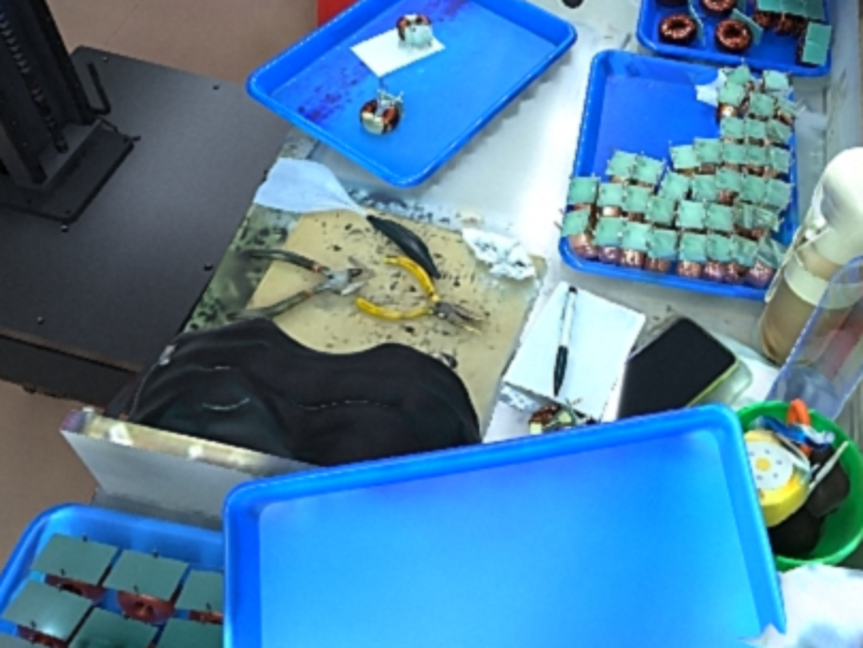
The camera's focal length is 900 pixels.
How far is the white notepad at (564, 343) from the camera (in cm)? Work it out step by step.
Real size ≈ 9.8 cm
Opposite edges: (530, 328), (622, 370)
Size in the image = √((622 − 530)² + (370 − 328)²) = 101 px
Depth = focal length × real size / size in the image = 900 × 9.8 / 101 = 87.3 cm
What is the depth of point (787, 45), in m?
1.181
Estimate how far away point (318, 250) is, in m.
0.904
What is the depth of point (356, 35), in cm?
111.5
